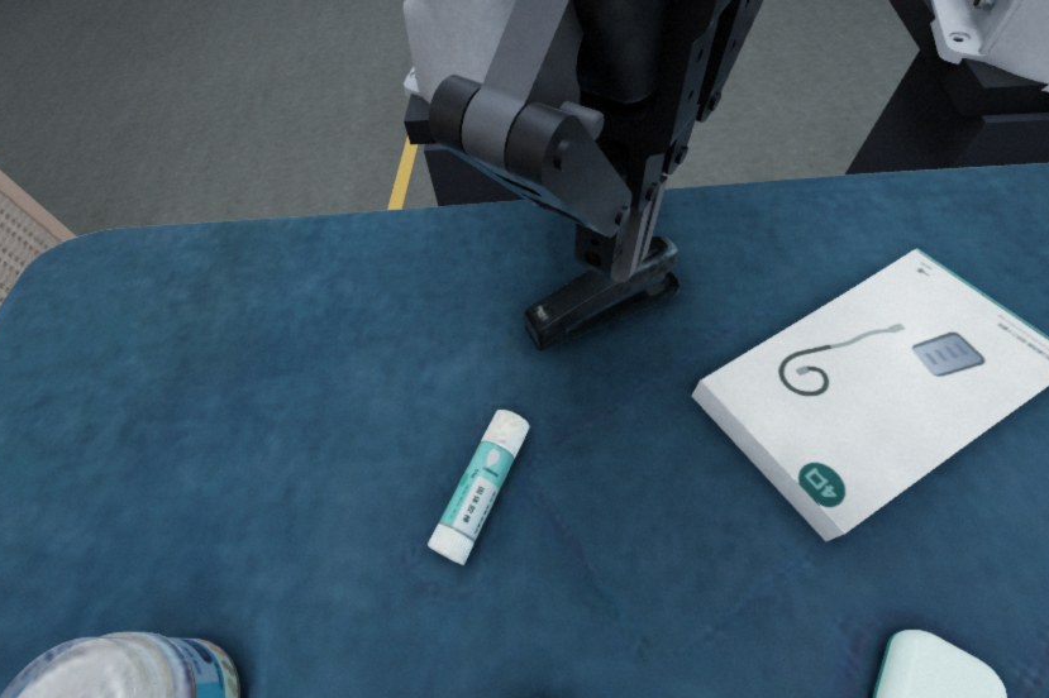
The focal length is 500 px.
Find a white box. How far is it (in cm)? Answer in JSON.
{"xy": [821, 390], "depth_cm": 29.9}
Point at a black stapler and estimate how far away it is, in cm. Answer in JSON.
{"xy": [610, 299], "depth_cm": 34.0}
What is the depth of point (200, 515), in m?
0.33
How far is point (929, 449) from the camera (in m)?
0.28
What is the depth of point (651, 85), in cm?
10.3
